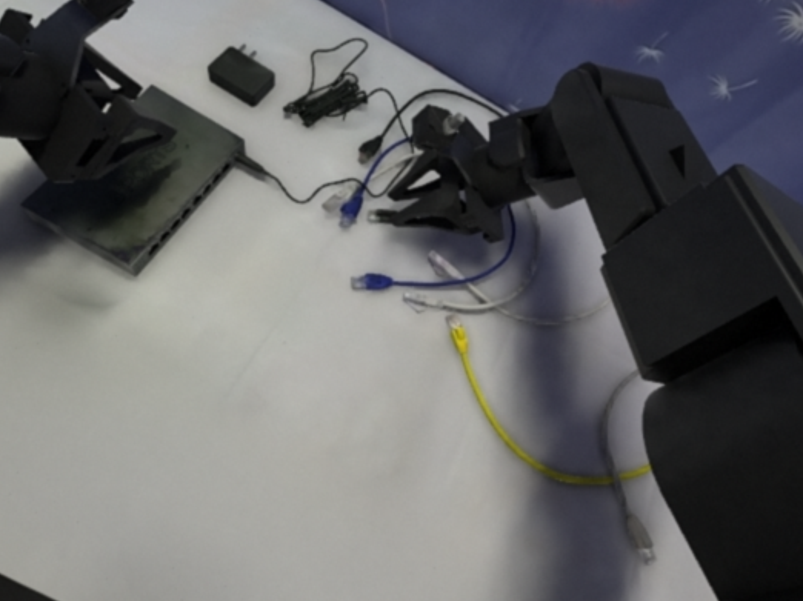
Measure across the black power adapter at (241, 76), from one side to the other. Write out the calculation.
Real size ≈ 4.4 cm
Edge pixels: (226, 92), (256, 61)
Size in the image = √((256 - 226)² + (92 - 61)²) = 43 px
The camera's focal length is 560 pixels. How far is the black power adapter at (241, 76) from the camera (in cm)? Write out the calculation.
Depth = focal length × real size / size in the image = 560 × 4.4 / 43 = 57.3 cm
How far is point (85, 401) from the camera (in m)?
0.432
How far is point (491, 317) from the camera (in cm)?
56.4
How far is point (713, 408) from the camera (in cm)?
25.8
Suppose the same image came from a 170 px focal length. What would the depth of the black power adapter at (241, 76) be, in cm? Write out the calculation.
Depth = focal length × real size / size in the image = 170 × 4.4 / 43 = 17.4 cm
